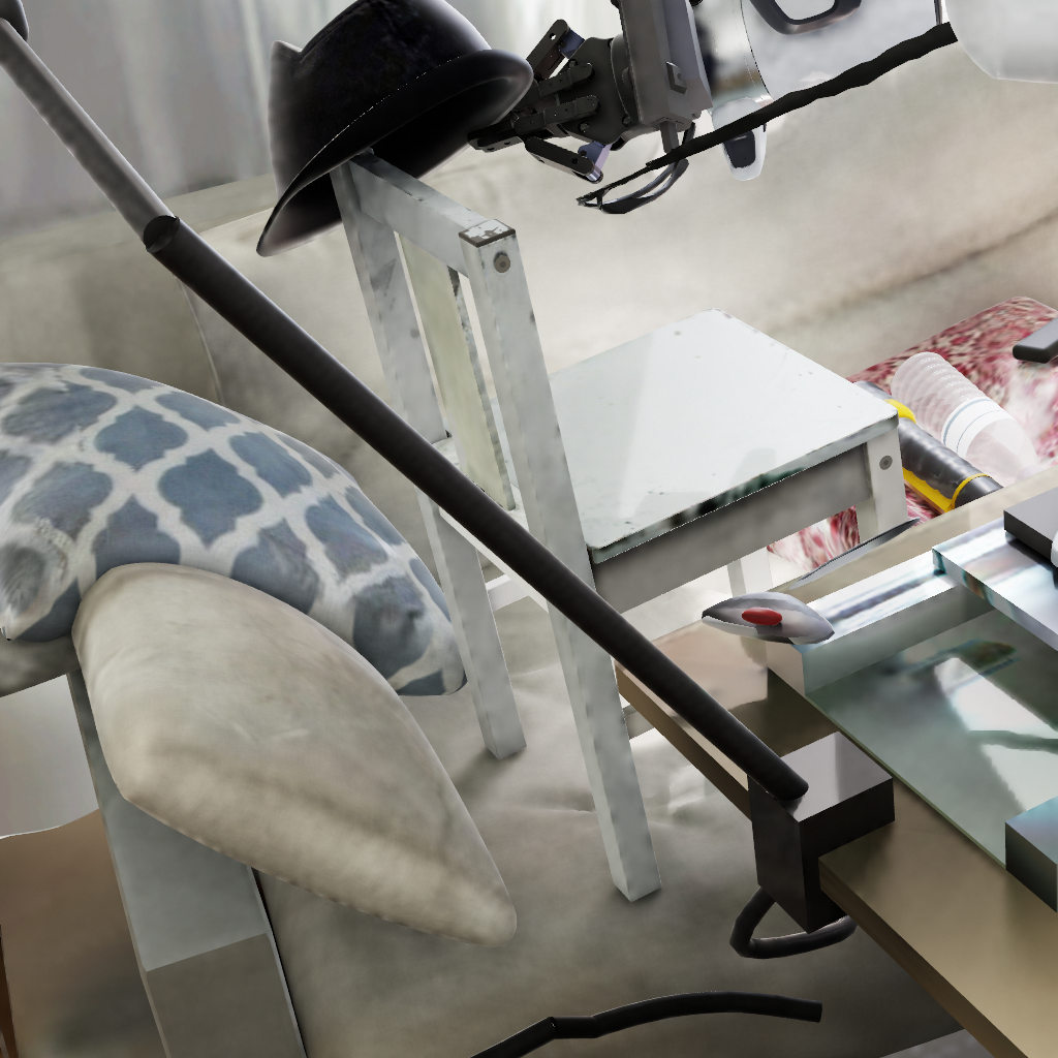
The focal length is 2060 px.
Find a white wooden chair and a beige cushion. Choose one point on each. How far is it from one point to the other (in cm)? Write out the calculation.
White wooden chair: pixel (800, 442), depth ≈ 149.5 cm
Beige cushion: pixel (328, 783), depth ≈ 144.7 cm
Gap across the image ≈ 41.5 cm
Depth gap = 149.5 − 144.7 = 4.8 cm
Distance = √(gap across the image² + depth gap²) = √(41.5² + 4.8²) = 41.8 cm
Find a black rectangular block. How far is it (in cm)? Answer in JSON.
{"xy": [1045, 338], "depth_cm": 192.9}
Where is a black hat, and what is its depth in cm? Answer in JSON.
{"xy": [331, 103], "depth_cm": 135.9}
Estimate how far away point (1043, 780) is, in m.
1.119
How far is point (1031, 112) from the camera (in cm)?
209.1
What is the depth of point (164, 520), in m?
1.653
